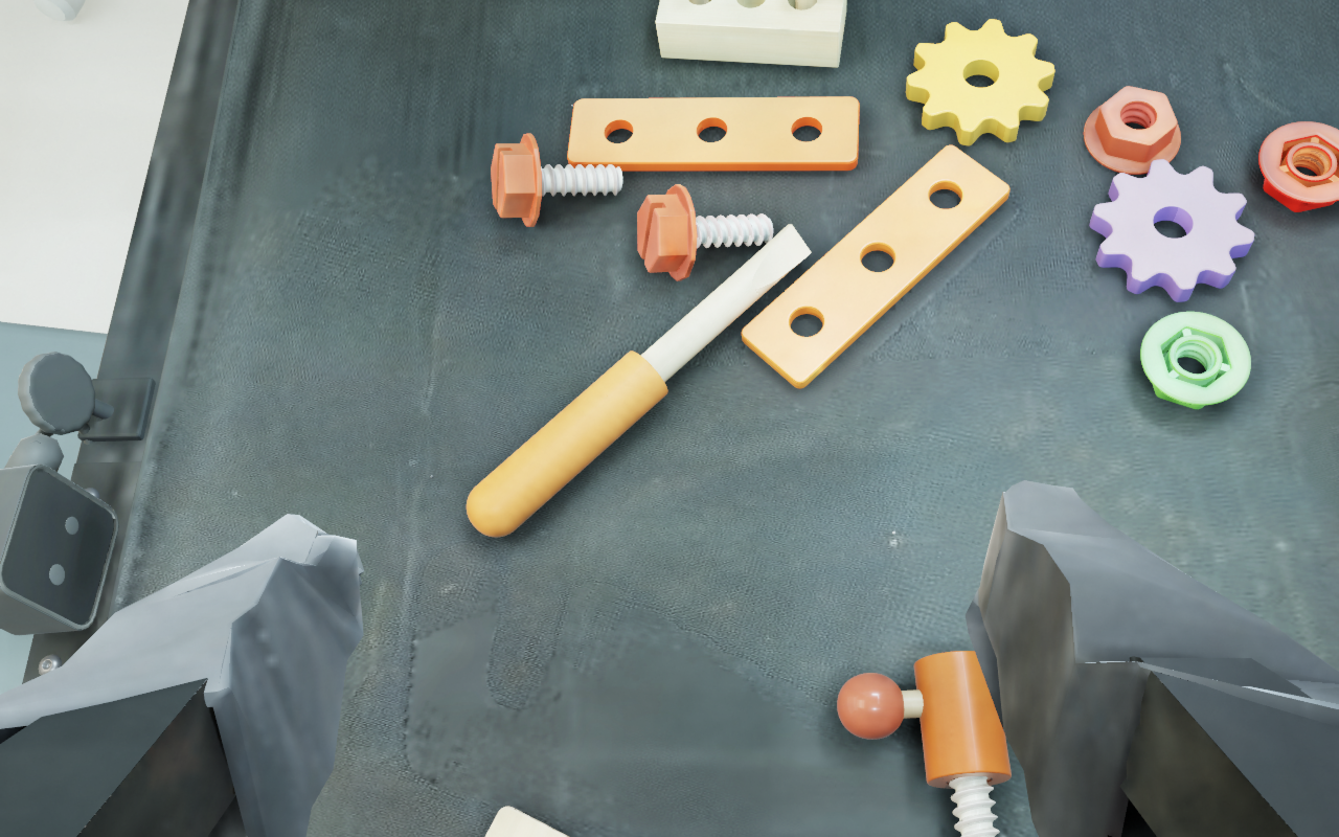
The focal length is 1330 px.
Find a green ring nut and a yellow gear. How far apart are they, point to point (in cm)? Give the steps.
Green ring nut: at (1216, 336), depth: about 43.7 cm
Yellow gear: at (1008, 100), depth: about 49.1 cm
Difference in the image plane: about 10.6 cm
Depth difference = 49.1 - 43.7 = 5.4 cm
Straight-line distance = sqrt(difference in the image plane^2 + depth difference^2) = sqrt(10.6^2 + 5.4^2) = 11.9 cm
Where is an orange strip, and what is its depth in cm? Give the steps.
Position in the image: (841, 306)
Edges: (848, 234), (904, 294)
Size in the image = sqrt((904 - 848)^2 + (294 - 234)^2) = 82 px
Real size: about 3.1 cm
Distance from the camera = focal length * real size / size in the image = 1330 * 3.1 / 82 = 50.3 cm
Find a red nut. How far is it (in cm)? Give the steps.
Position in the image: (1283, 146)
Edges: (1298, 121), (1298, 212)
Size in the image = 212 - 121 = 91 px
Real size: about 3.3 cm
Distance from the camera = focal length * real size / size in the image = 1330 * 3.3 / 91 = 48.2 cm
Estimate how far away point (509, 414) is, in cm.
46.7
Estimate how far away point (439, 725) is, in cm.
42.1
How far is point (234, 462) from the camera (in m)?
0.471
